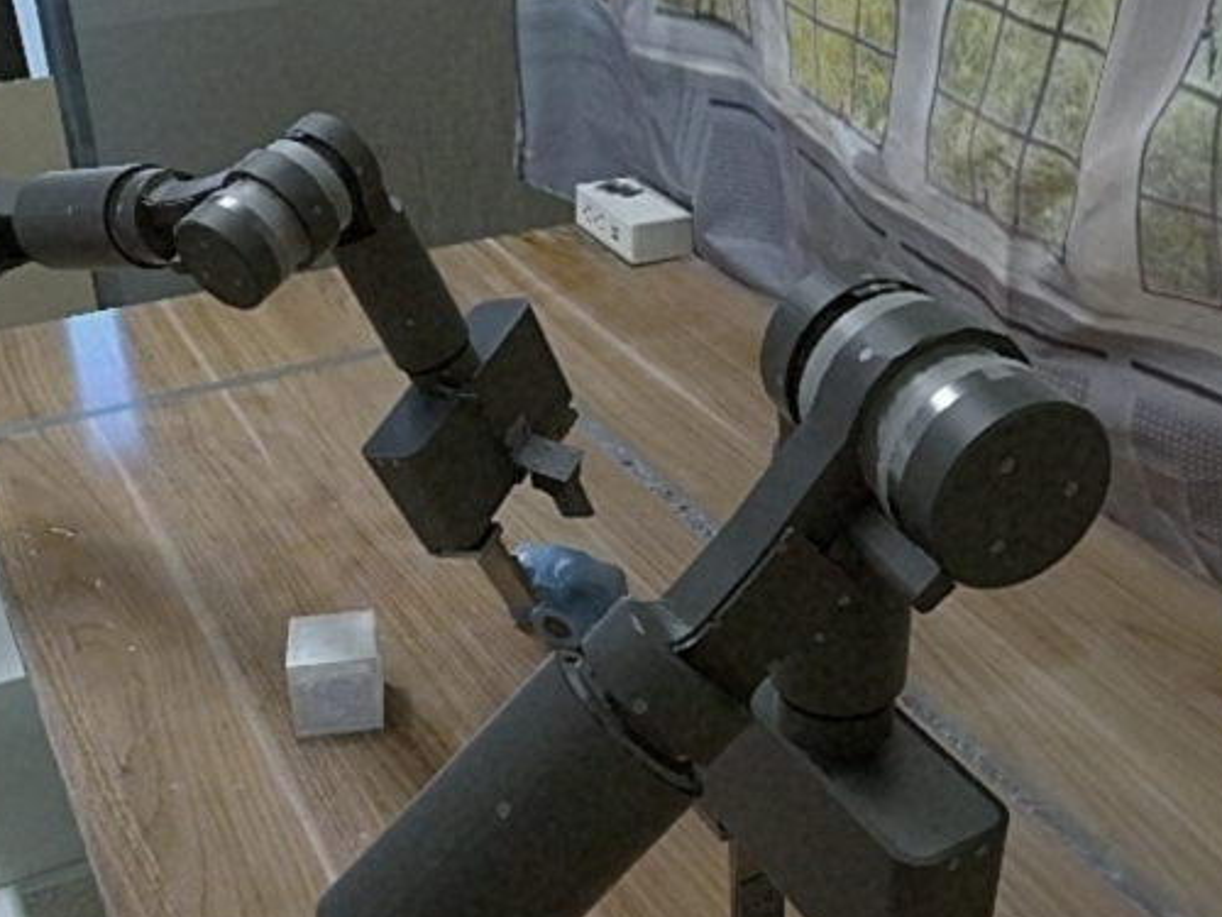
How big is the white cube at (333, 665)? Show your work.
Physical span ~ 7.3 cm
Opposite edges: (328, 614), (340, 733)
Apparent span = sqrt((340 - 328)**2 + (733 - 614)**2) = 120 px
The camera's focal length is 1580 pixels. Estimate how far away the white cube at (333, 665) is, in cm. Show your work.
Depth = focal length * physical span / apparent span = 1580 * 7.3 / 120 = 96.1 cm
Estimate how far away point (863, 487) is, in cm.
44.1
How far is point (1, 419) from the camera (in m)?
1.320
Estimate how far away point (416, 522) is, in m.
0.909
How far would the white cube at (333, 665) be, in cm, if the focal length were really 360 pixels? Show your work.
Depth = focal length * physical span / apparent span = 360 * 7.3 / 120 = 21.9 cm
